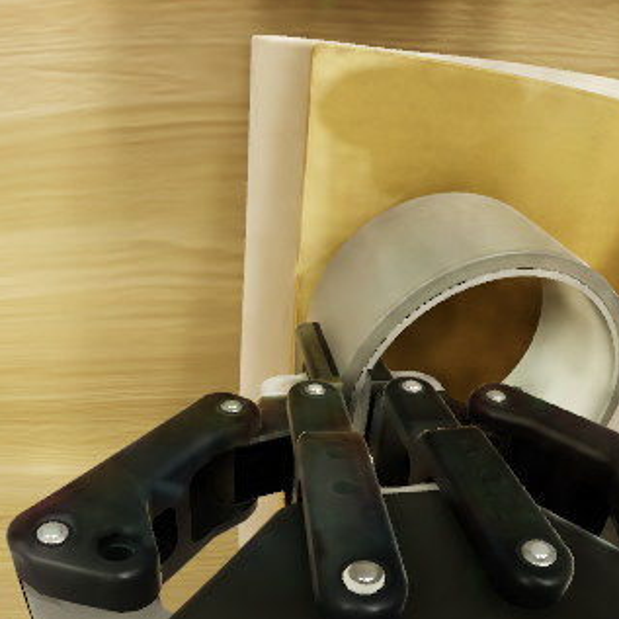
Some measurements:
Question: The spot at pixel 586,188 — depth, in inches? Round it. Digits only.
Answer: 7

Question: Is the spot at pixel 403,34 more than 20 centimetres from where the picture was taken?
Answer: Yes

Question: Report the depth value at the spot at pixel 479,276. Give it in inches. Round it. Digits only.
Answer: 5

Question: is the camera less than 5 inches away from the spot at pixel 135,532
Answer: Yes

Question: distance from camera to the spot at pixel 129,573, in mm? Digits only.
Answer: 73

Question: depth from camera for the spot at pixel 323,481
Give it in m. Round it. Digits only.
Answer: 0.09

